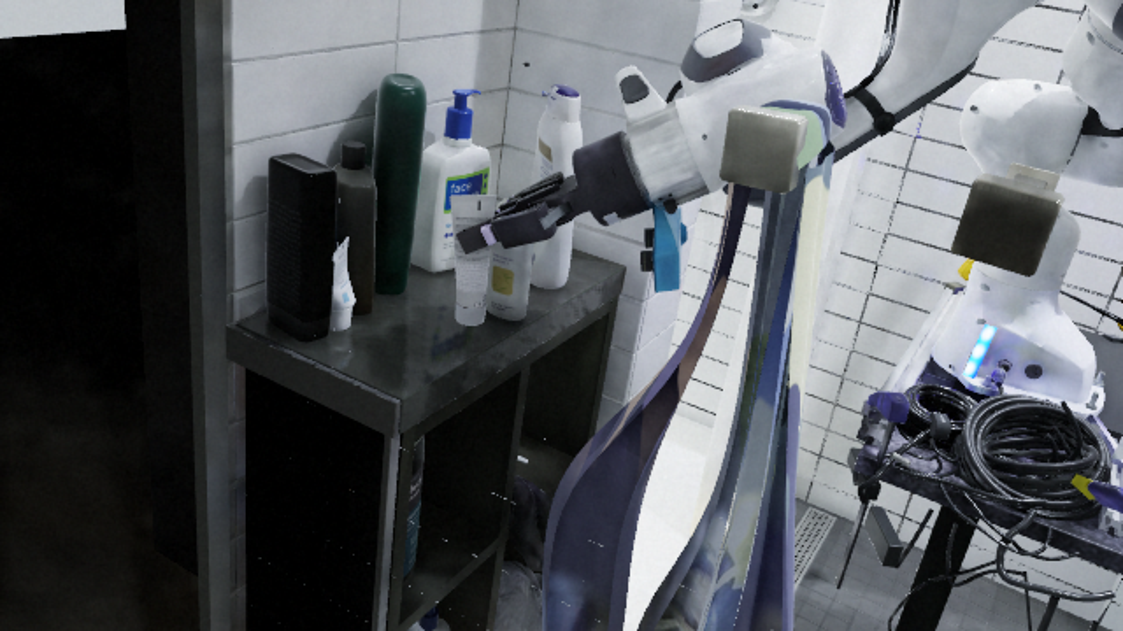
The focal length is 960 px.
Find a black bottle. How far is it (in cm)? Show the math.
Pixel: (297, 195)
Endpoints: (298, 341), (302, 156)
Apparent size = sqrt((302 - 298)^2 + (341 - 156)^2) = 185 px
True size ≈ 17.5 cm
Distance = focal length * true size / apparent size = 960 * 17.5 / 185 = 90.8 cm
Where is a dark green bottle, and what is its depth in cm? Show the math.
Pixel: (395, 209)
Endpoints: (390, 273), (403, 73)
Apparent size = sqrt((403 - 390)^2 + (273 - 73)^2) = 200 px
True size ≈ 20.7 cm
Distance = focal length * true size / apparent size = 960 * 20.7 / 200 = 99.4 cm
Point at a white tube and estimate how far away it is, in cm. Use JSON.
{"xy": [474, 291], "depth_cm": 91.0}
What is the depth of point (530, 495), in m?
1.18
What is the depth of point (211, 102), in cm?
84.2
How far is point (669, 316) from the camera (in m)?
1.33
